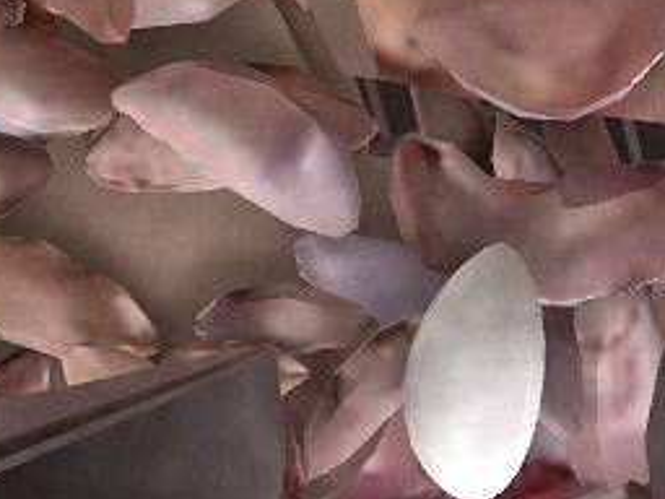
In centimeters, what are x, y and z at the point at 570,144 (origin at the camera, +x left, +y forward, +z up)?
(-2.4, 12.3, 1.1)

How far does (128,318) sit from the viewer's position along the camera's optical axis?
0.119 meters

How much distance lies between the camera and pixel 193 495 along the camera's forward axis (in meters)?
0.067

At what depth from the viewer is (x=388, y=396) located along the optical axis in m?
0.110

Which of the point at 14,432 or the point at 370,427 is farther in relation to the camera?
the point at 370,427

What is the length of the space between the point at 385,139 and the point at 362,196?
11mm

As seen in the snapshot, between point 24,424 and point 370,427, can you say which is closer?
point 24,424

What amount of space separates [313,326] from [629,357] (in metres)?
0.030

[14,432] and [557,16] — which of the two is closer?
[14,432]

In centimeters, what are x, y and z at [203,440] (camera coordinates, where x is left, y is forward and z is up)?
(0.7, 6.9, -1.1)

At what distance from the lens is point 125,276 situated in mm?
123

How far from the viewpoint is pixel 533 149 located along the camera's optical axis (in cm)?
11.6

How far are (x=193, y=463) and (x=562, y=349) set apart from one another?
0.185 ft

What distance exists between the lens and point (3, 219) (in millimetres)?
123

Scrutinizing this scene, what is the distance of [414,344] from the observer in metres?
0.104

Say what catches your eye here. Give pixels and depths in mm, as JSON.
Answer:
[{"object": "loose clove", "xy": [479, 339], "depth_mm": 101}]

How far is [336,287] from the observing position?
11.6 centimetres
